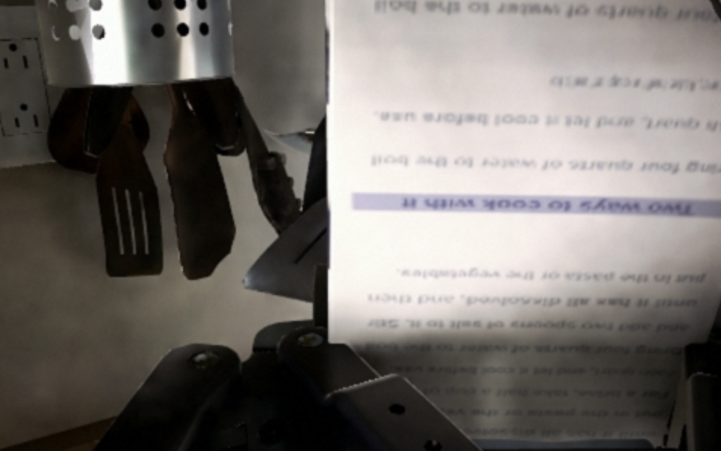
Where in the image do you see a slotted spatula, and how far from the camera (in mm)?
(136, 176), 475 mm

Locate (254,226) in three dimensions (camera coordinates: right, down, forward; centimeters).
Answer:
(-9.6, 0.1, 59.2)

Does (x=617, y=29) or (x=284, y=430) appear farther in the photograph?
(x=284, y=430)

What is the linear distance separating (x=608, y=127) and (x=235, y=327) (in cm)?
54.3

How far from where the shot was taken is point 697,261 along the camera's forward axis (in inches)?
4.39

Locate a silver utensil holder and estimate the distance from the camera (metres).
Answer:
(130, 15), 0.364 metres

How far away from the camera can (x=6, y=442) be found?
1.729 feet

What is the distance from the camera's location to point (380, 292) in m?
0.11

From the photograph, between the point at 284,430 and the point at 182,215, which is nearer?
the point at 284,430

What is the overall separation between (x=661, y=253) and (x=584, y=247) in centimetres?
1.3

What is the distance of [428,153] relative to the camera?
101 millimetres

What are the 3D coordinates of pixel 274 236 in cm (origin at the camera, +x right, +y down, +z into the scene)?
(-8.0, 1.1, 60.5)

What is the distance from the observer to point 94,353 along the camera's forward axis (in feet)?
1.79

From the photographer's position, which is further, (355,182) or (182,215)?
(182,215)

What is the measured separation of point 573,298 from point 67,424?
0.54 meters

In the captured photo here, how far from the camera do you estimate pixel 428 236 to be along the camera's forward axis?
108 millimetres

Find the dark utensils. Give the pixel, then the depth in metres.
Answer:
(215, 224), 0.455 metres

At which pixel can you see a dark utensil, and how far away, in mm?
(114,103), 390 mm

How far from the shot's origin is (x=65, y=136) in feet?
1.51

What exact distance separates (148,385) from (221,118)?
32.9 cm

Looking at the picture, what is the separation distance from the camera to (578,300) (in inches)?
4.51
